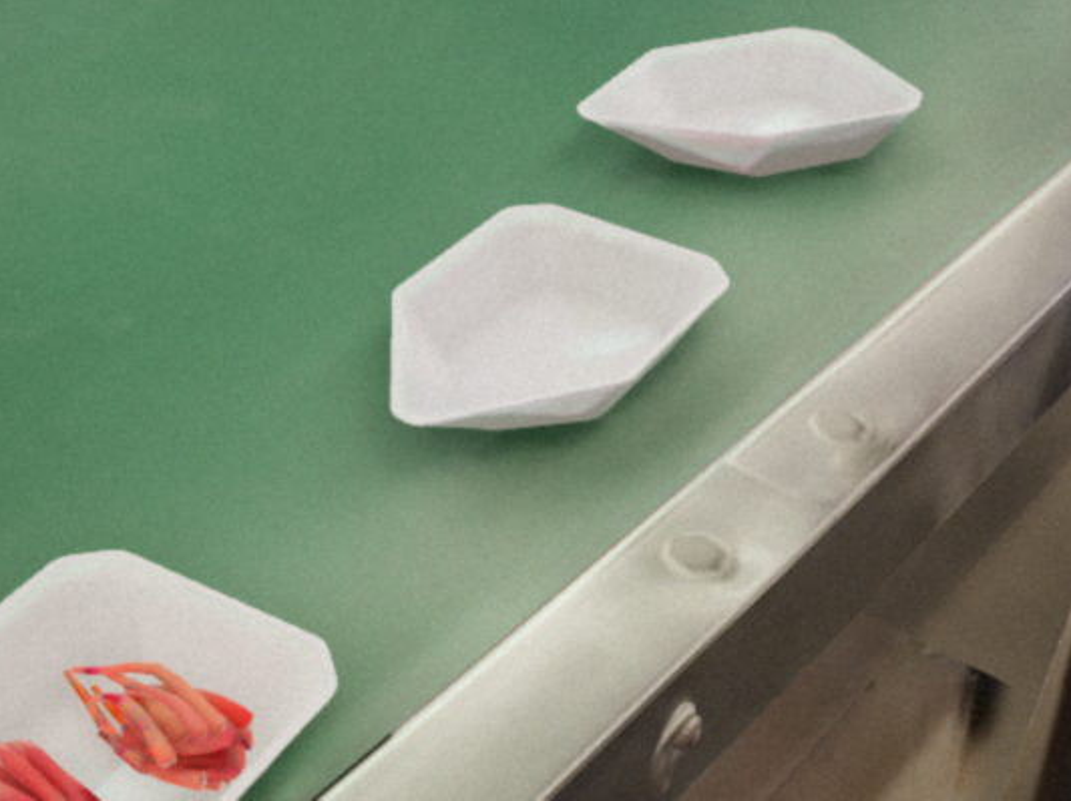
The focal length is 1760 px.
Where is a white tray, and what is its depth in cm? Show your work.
Pixel: (619, 298)
Edge pixels: (391, 314), (696, 320)
Size in pixels = sqrt((696 - 391)^2 + (320 - 314)^2) = 305 px
True size ≈ 9.3 cm
Distance = focal length * true size / size in pixels = 1760 * 9.3 / 305 = 53.7 cm
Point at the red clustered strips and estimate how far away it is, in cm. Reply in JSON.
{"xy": [205, 727], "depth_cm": 39.5}
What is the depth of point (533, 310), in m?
0.583
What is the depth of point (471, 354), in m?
0.560
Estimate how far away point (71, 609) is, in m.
0.433
